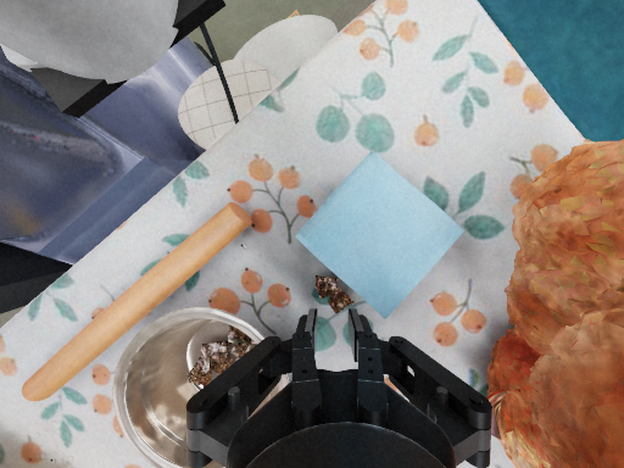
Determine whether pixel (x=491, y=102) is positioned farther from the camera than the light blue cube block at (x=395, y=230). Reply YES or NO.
YES
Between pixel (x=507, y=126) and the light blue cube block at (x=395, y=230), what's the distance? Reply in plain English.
159mm
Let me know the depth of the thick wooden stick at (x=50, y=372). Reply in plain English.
222mm.
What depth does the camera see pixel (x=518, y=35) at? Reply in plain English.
171mm or so.
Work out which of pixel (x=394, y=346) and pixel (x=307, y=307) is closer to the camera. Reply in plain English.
Pixel (x=394, y=346), I think.
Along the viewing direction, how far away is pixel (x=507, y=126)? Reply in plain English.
That's 179mm.
